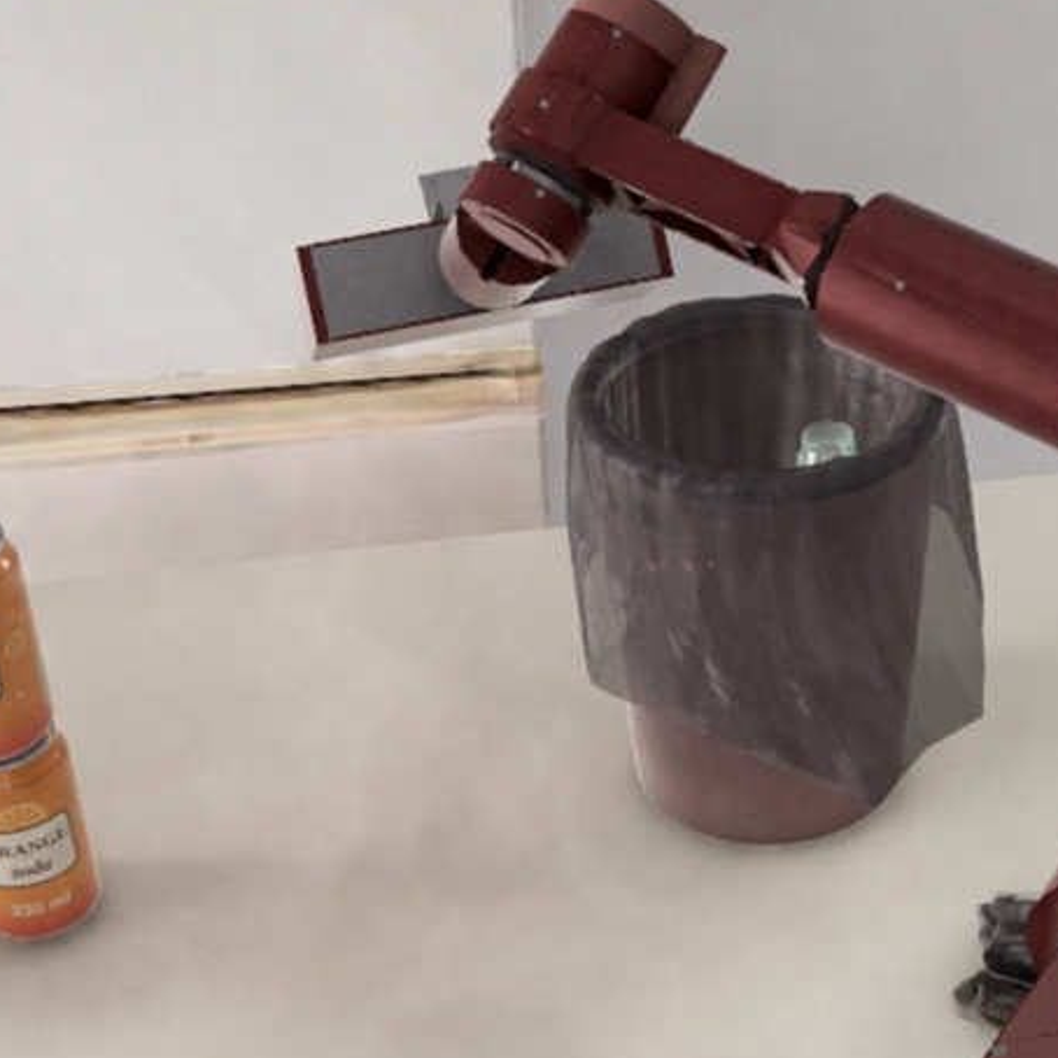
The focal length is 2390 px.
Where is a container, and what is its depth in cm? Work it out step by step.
Pixel: (816, 628)
Opposite edges: (573, 569), (976, 537)
Size in the image = √((976 - 573)² + (569 - 537)²) = 404 px
True size ≈ 21.1 cm
Distance = focal length · true size / size in the image = 2390 · 21.1 / 404 = 124.8 cm
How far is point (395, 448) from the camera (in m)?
1.691
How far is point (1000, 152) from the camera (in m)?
2.313
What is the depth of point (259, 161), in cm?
155.4
